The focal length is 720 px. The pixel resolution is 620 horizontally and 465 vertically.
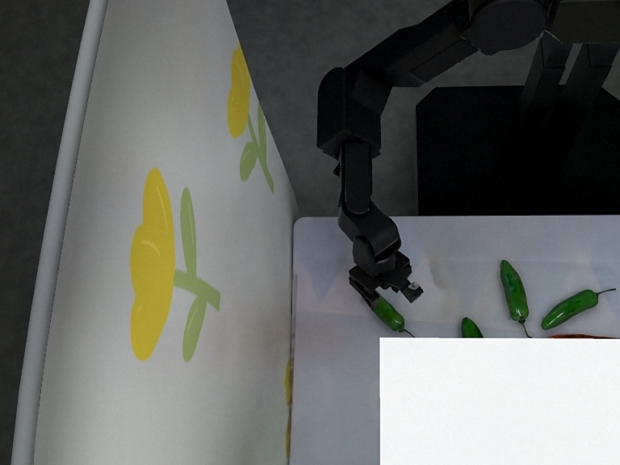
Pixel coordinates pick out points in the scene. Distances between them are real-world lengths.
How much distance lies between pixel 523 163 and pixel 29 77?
179.5 cm

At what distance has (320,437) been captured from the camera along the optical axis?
1.396 meters

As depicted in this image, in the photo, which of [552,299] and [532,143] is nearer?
[552,299]

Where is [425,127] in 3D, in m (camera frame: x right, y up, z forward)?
(0.346, 0.312, 2.144)

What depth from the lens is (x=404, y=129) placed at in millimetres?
2433

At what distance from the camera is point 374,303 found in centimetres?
134.9

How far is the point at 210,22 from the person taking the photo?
3.054 ft

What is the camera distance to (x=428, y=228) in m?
1.521

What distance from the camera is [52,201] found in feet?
1.799

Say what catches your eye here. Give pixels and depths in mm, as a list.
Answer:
- green pepper (383, 310): 1430 mm

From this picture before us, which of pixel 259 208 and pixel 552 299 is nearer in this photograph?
pixel 259 208

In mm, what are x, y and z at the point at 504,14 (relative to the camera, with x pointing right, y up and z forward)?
(305, 342, 1120)

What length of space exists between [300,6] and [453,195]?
103.2 cm

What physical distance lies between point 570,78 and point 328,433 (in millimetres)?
953

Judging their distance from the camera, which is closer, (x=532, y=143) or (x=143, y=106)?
(x=143, y=106)

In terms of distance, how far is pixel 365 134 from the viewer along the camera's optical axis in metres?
1.334

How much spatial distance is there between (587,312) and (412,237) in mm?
382

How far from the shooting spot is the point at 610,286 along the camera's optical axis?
4.724 ft
